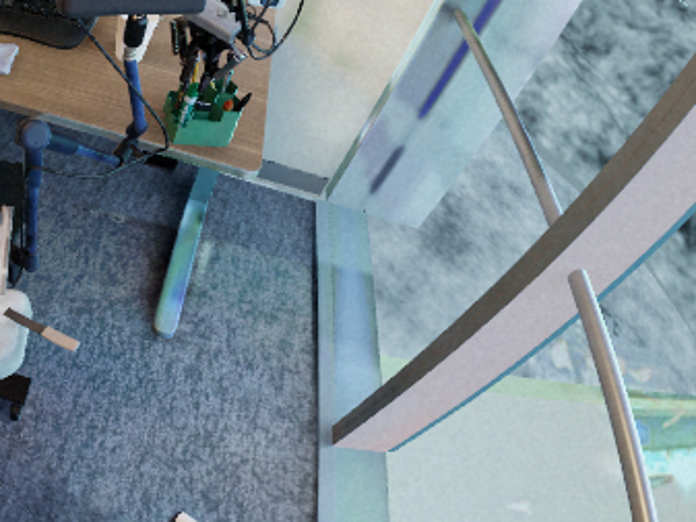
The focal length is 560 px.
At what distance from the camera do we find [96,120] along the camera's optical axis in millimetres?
899

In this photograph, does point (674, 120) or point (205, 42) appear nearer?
point (674, 120)

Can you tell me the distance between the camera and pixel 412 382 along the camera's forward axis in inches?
49.97

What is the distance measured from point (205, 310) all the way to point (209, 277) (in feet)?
0.411

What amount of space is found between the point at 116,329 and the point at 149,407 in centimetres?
24.9

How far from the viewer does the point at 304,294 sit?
1.865 meters

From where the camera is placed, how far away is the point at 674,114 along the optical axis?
0.726 m

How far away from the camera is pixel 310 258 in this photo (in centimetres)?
197.1

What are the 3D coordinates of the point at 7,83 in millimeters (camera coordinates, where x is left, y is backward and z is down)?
(615, -850, -312)

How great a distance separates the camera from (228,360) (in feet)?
5.219

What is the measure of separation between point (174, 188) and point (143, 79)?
2.906ft

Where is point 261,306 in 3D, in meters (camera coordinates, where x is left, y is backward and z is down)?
(0.269, -1.756, 0.144)

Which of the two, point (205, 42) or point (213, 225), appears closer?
point (205, 42)

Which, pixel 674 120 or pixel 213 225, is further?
pixel 213 225

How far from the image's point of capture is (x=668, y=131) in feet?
2.413

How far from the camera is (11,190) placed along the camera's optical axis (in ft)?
2.394

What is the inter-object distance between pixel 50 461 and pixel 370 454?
87.7 cm

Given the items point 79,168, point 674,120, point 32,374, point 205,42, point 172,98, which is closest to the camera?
point 674,120

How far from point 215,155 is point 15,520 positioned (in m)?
0.965

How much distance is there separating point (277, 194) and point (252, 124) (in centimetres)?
101.0

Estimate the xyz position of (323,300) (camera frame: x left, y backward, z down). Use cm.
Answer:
(8.0, -186.3, 12.9)

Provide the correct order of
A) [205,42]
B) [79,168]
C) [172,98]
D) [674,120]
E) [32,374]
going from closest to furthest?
[674,120]
[205,42]
[172,98]
[32,374]
[79,168]

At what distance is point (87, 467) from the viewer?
122.2 centimetres
